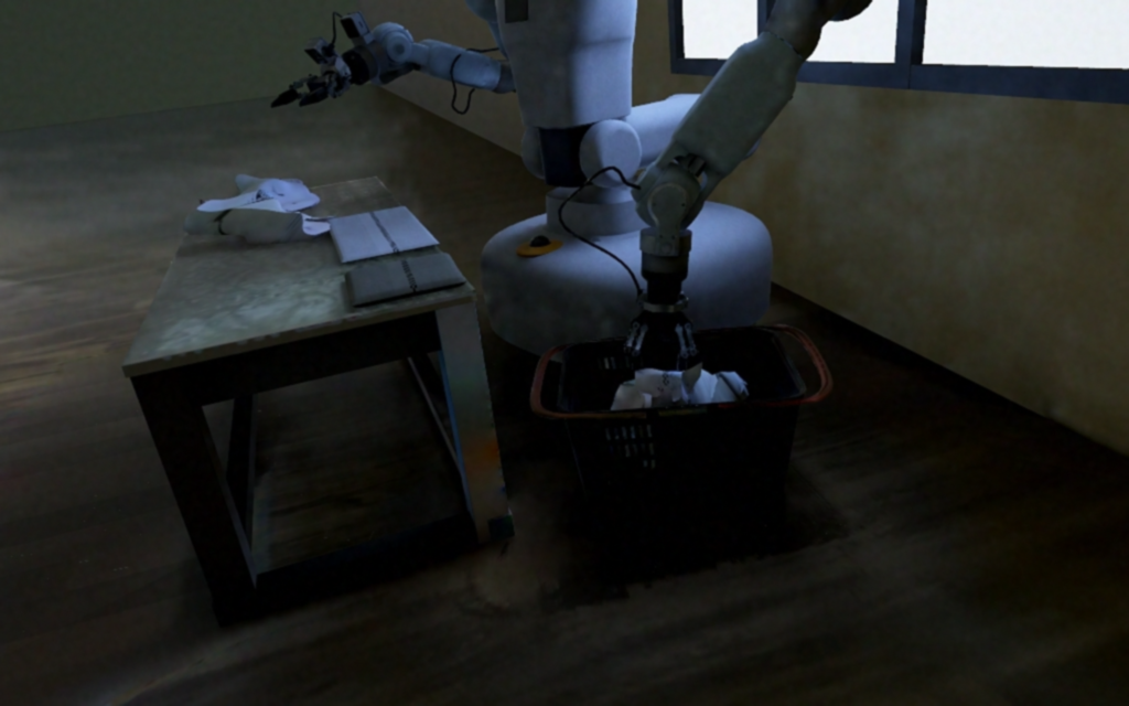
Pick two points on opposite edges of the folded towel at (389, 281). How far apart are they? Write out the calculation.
Physical size ≈ 14.3 cm
Edge pixels: (347, 290), (457, 268)
Size in the image = √((457 - 347)² + (290 - 268)²) = 112 px
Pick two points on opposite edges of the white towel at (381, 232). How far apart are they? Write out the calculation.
Physical size ≈ 14.4 cm
Edge pixels: (334, 242), (422, 224)
Size in the image = √((422 - 334)² + (242 - 224)²) = 90 px
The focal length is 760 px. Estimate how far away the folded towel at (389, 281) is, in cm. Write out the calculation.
Depth = focal length × physical size / size in the image = 760 × 14.3 / 112 = 97.0 cm
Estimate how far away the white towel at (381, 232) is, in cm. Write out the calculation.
Depth = focal length × physical size / size in the image = 760 × 14.4 / 90 = 121.6 cm
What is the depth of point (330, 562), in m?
1.032
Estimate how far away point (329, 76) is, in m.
1.472
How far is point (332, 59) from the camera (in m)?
1.506
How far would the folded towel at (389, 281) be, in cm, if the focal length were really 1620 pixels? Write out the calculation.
Depth = focal length × physical size / size in the image = 1620 × 14.3 / 112 = 206.8 cm
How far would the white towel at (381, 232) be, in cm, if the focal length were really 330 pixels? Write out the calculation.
Depth = focal length × physical size / size in the image = 330 × 14.4 / 90 = 52.8 cm
